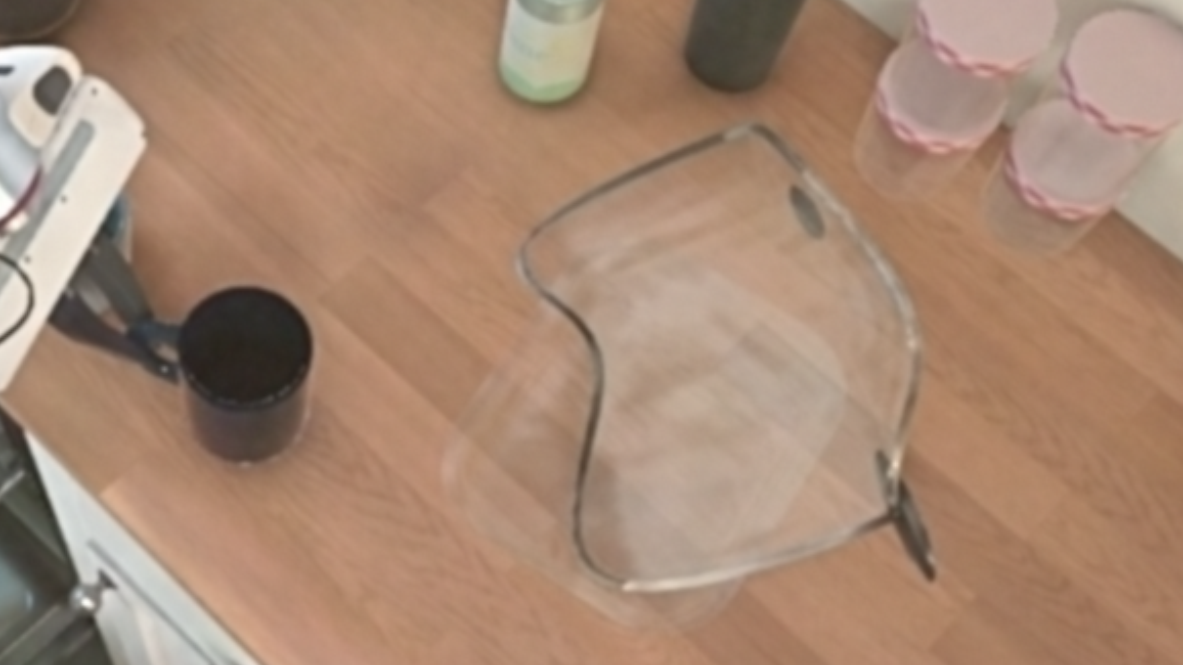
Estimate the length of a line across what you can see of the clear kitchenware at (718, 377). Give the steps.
Physical size ~ 20.7 cm
Edge pixels: (591, 403), (920, 336)
Size in pixels = sqrt((920 - 591)**2 + (403 - 336)**2) = 336 px
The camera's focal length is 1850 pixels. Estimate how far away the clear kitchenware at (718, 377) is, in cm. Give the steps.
Distance from the camera = focal length * physical size / size in pixels = 1850 * 20.7 / 336 = 114.0 cm
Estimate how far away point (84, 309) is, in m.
1.130
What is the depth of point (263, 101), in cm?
134.6
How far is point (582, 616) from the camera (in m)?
1.194
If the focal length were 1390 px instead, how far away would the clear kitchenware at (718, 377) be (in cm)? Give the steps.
Distance from the camera = focal length * physical size / size in pixels = 1390 * 20.7 / 336 = 85.6 cm
